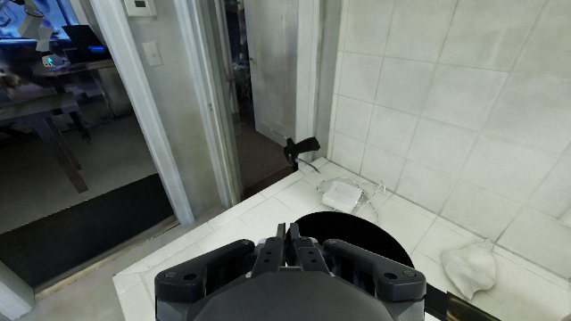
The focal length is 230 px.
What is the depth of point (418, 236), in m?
0.512
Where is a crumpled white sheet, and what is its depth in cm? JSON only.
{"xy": [473, 266], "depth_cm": 43.7}
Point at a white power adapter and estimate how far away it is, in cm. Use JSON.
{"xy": [343, 201], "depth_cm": 56.7}
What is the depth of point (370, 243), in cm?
20.7
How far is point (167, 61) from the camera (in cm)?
121.7
